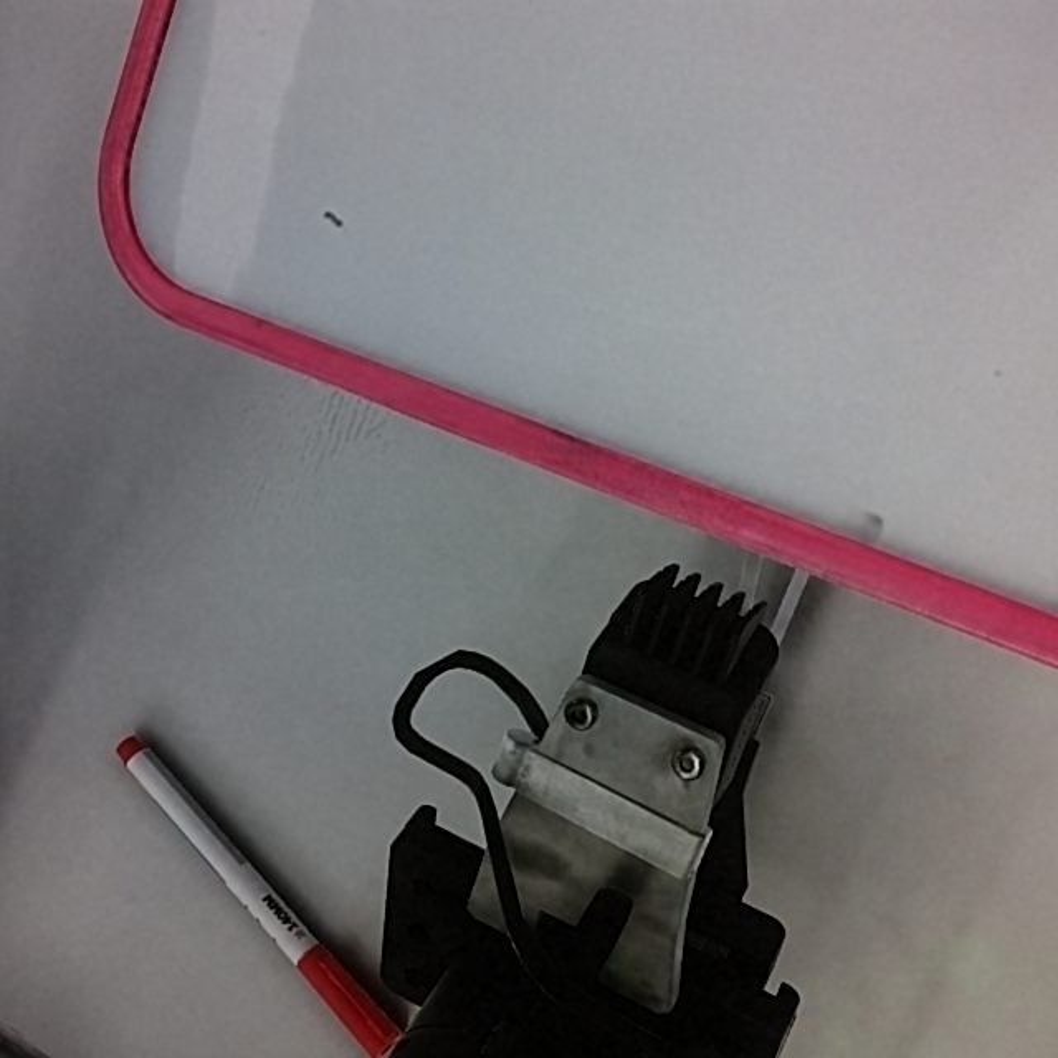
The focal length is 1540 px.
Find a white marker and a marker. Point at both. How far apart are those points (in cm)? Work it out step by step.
White marker: pixel (276, 926), depth ≈ 50.5 cm
Marker: pixel (344, 997), depth ≈ 49.4 cm
Gap in the image plane ≈ 3.1 cm
Depth gap = 50.5 - 49.4 = 1.1 cm
Distance = √(gap in the image plane² + depth gap²) = √(3.1² + 1.1²) = 3.3 cm
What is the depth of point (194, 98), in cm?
24.7
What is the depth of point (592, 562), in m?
0.497
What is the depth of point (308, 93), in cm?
23.8
